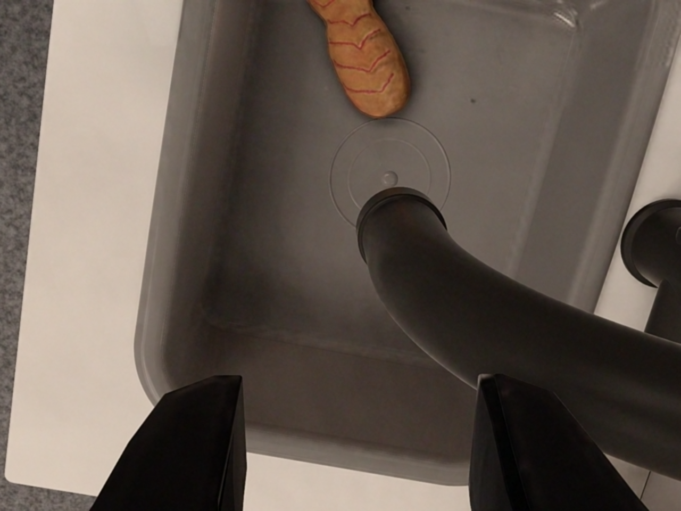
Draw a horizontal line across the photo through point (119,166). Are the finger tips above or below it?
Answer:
Below.
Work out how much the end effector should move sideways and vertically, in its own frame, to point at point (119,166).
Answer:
8.8 centimeters left and 2.9 centimeters down.
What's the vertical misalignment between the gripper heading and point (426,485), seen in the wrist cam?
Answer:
16.9 centimeters down.
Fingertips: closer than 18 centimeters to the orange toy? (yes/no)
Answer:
No.
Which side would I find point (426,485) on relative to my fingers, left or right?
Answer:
Right.
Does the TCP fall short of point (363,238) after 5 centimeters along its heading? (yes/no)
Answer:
Yes.
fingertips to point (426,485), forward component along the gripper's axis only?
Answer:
16.4 centimeters.
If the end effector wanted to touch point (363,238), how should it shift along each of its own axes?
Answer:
0.4 centimeters right, 1.9 centimeters down and 10.6 centimeters forward.
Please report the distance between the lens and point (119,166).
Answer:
30.4 centimeters.
